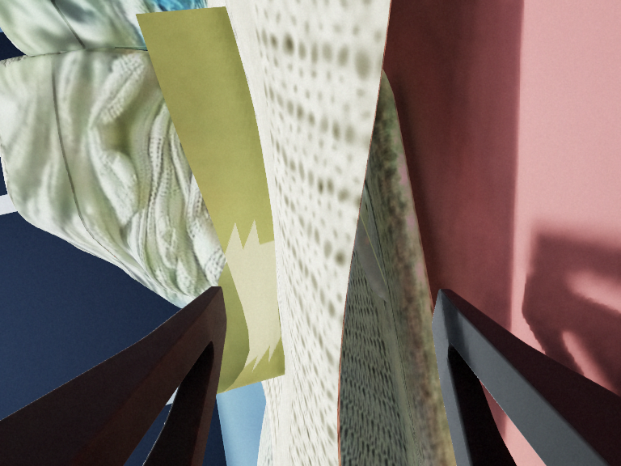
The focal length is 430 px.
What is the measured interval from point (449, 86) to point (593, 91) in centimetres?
5.6

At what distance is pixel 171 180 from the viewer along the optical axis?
0.70m

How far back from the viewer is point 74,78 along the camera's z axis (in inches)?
29.83

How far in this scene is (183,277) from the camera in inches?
26.41

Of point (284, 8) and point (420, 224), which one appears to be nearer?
point (284, 8)

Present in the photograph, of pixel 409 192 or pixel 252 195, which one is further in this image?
pixel 252 195

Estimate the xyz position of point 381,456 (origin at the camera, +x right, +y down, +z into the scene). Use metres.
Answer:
(0.043, 0.136, 0.263)

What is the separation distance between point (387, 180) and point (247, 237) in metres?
0.09

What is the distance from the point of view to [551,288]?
10.3 centimetres

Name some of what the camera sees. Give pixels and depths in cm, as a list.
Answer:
- rumpled knitted fabric [130,115]: 74.3 cm

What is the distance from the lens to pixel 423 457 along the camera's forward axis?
0.543ft

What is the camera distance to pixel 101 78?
2.468 feet

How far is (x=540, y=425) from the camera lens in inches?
2.55

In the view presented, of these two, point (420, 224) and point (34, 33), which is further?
point (34, 33)

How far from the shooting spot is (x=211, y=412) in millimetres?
107

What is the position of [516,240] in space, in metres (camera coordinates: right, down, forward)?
(0.054, 0.002, 0.113)

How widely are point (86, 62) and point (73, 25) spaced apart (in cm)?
6.0

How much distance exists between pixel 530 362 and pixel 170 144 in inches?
28.62
